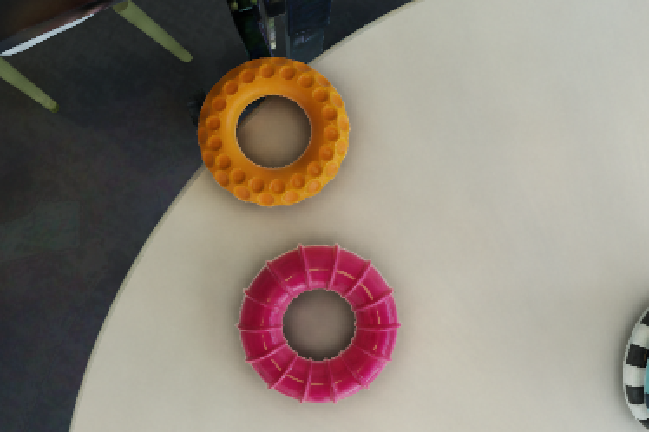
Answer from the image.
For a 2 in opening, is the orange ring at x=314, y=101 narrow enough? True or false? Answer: False
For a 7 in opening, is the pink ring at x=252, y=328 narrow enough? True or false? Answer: True
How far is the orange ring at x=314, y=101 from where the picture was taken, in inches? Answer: 12.9 in.
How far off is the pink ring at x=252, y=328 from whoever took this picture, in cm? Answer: That's 33.3 cm.
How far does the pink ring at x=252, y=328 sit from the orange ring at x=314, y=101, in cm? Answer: Roughly 13.4 cm in a straight line.
